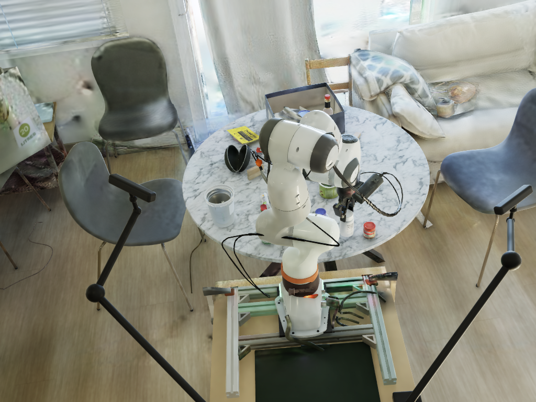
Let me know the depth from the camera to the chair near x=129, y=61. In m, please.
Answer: 3.57m.
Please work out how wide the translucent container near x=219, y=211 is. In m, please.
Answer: 0.10m.
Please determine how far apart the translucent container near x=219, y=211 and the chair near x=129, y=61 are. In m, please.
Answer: 1.69m.
